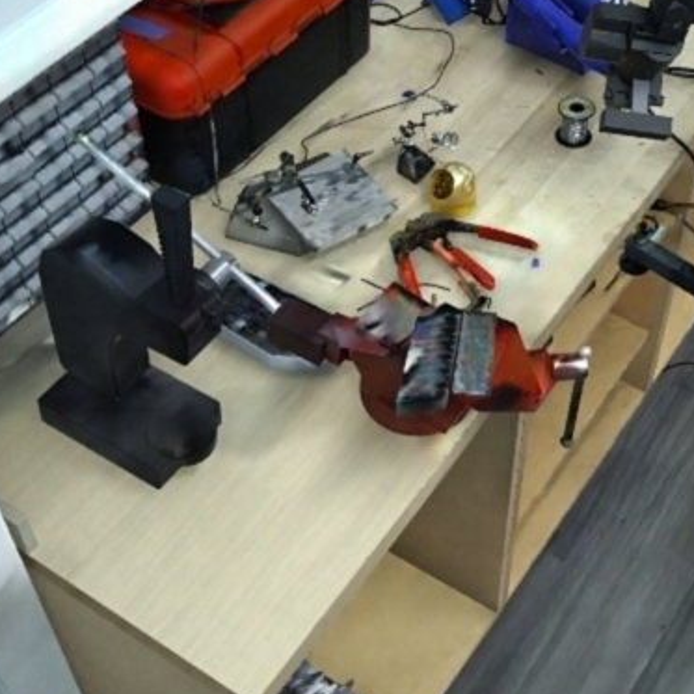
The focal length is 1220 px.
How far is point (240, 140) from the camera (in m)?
1.791
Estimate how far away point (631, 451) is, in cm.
258.9
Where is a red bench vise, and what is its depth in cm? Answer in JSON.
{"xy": [404, 363], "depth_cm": 140.8}
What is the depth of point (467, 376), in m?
1.328
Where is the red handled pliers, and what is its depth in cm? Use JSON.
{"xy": [425, 226], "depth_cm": 170.3}
